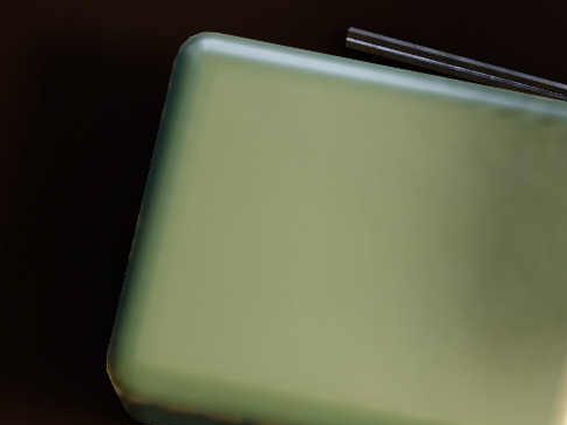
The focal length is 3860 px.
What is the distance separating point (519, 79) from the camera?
2.189 meters

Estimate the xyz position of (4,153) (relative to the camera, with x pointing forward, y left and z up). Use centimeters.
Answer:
(224.1, 16.2, 3.4)

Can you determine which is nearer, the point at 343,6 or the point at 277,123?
the point at 277,123

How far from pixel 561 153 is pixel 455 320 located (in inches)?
4.30

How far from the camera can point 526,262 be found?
6.847 feet

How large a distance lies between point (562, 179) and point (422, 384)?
5.38 inches

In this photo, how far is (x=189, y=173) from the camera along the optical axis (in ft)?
6.909

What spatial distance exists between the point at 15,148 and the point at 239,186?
0.192m

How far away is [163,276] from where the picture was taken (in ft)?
6.869

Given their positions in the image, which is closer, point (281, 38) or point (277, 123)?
point (277, 123)

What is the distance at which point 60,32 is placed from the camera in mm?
2256

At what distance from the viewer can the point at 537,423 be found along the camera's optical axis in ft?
6.781

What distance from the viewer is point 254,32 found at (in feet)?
7.385

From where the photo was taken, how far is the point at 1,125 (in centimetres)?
224.5

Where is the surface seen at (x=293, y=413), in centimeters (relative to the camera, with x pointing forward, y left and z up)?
(207.9, -0.5, -10.9)

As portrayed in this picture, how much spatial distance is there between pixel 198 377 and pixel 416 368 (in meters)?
0.118
